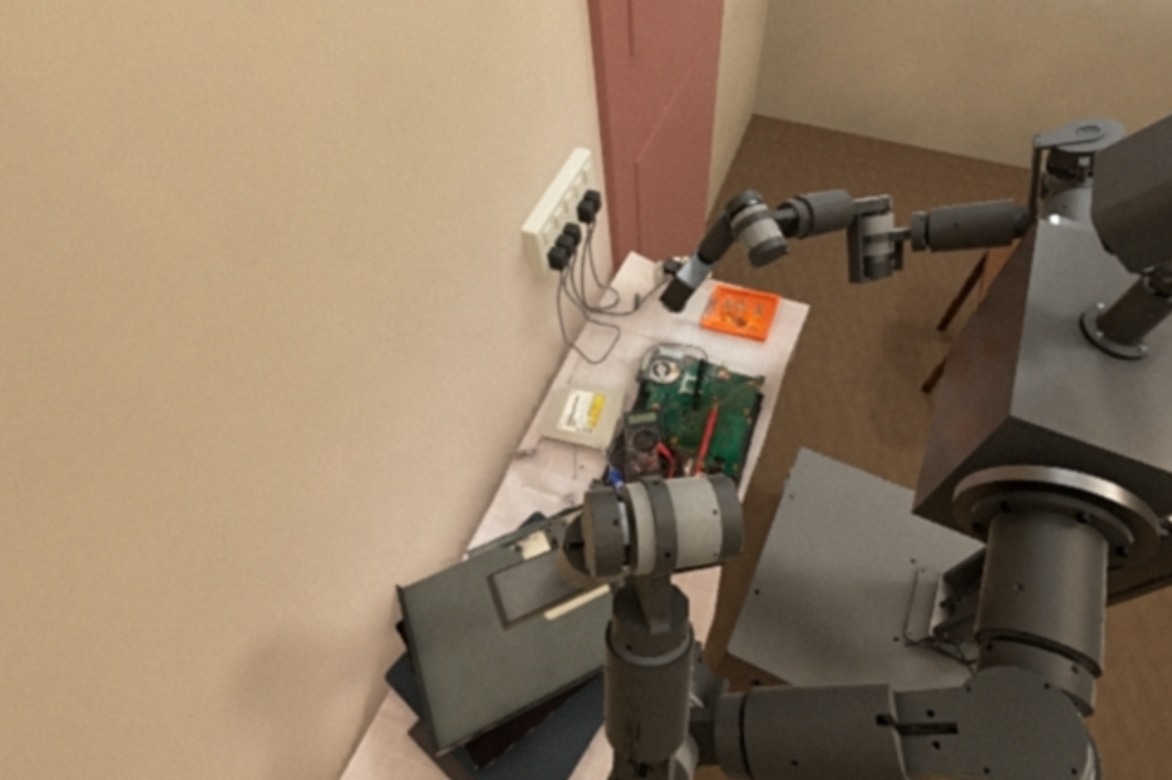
### Please tell me the depth of the orange tool tray at (x=745, y=320) as seen from the camera.
A) 120.9 cm B) 28.9 cm C) 75.1 cm D) 46.6 cm
A)

### The light grey optical drive at (x=600, y=419): how wide?
A) 13.0 cm B) 7.3 cm
A)

